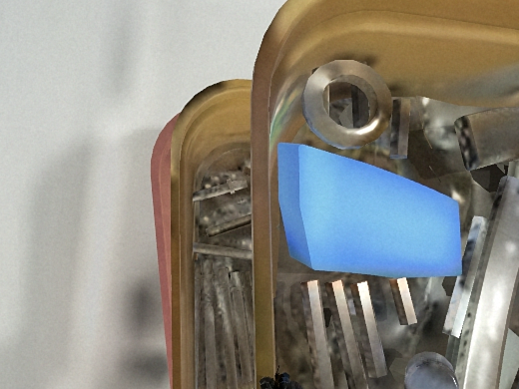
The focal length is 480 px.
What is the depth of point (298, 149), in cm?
11.6
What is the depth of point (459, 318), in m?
0.122
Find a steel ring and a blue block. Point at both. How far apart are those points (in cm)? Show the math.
Steel ring: pixel (309, 108), depth ≈ 11.0 cm
Blue block: pixel (386, 210), depth ≈ 11.9 cm
Difference in the image plane ≈ 3.1 cm
Depth difference = 11.9 - 11.0 = 0.9 cm
Straight-line distance = √(difference in the image plane² + depth difference²) = √(3.1² + 0.9²) = 3.2 cm
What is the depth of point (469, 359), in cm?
12.0
